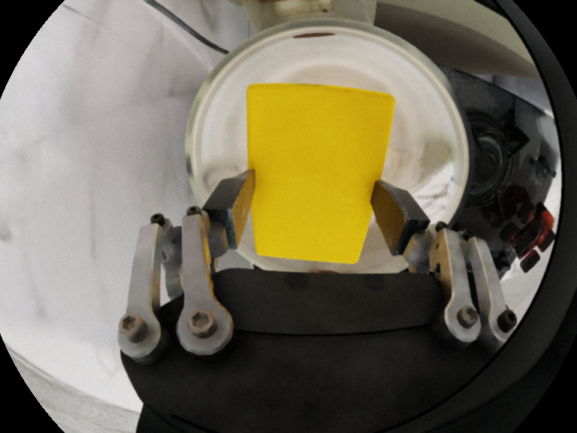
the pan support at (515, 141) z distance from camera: 154mm.
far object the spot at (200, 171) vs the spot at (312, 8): The spot at (200, 171).
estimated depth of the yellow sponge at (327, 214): 129mm.
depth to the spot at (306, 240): 142mm.
